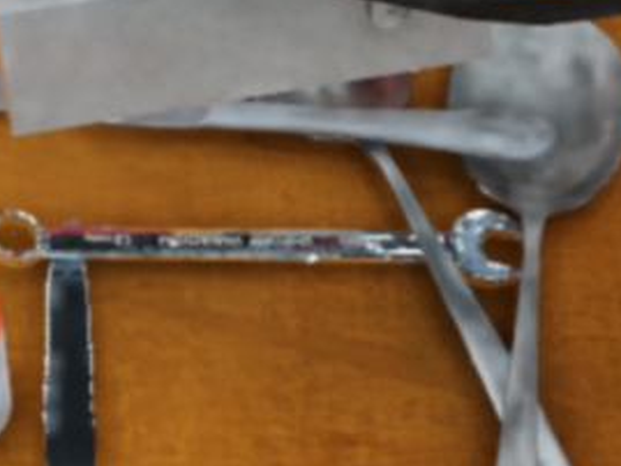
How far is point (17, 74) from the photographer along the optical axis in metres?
0.57

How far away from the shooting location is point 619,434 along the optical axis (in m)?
0.68

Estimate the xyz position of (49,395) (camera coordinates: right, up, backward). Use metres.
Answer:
(-0.077, -0.048, -0.657)

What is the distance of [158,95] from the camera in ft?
1.93

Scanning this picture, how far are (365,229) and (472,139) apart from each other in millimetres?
44

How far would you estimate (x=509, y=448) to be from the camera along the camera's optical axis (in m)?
0.65

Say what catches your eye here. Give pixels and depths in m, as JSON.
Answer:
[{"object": "silver combination wrench", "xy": [81, 247], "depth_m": 0.688}]

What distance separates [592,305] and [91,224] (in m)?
0.16

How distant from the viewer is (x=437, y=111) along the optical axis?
2.356ft

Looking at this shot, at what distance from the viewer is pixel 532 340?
0.68m

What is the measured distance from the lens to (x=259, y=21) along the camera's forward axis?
0.58 meters

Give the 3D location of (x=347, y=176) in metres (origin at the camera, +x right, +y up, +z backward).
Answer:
(0.012, 0.018, -0.726)

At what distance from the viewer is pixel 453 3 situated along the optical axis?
19.33 inches

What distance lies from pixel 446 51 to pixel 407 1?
10.8 centimetres
